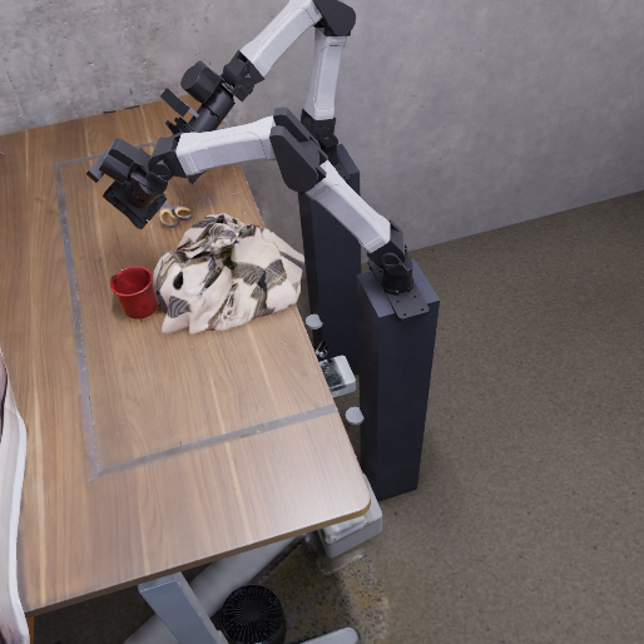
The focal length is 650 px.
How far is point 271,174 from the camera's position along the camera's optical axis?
7.675ft

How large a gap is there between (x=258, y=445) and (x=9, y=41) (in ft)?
4.516

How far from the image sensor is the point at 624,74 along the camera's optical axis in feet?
8.240

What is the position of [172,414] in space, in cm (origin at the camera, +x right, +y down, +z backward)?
(-29.0, 17.9, -124.3)

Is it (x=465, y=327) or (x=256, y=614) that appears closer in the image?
(x=256, y=614)

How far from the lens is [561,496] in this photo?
200.1cm

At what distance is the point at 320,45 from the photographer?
153.3 cm

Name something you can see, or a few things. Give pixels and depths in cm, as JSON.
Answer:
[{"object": "red cup", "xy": [129, 286], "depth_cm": 143.9}, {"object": "black cylinder", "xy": [254, 630], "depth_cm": 169.4}]

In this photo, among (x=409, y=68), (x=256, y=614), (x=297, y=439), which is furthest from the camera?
(x=409, y=68)

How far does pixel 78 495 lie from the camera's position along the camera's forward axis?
3.724 feet

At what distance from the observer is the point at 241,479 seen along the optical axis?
1.139 metres

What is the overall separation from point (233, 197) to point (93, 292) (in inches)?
17.29

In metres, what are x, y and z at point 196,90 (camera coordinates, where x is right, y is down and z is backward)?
(-0.270, -0.493, -1.429)

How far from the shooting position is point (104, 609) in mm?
1842

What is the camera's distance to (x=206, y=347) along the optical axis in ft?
4.437

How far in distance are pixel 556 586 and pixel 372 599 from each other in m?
0.528

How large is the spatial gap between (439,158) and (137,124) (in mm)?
1137

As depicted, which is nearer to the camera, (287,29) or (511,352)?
(287,29)
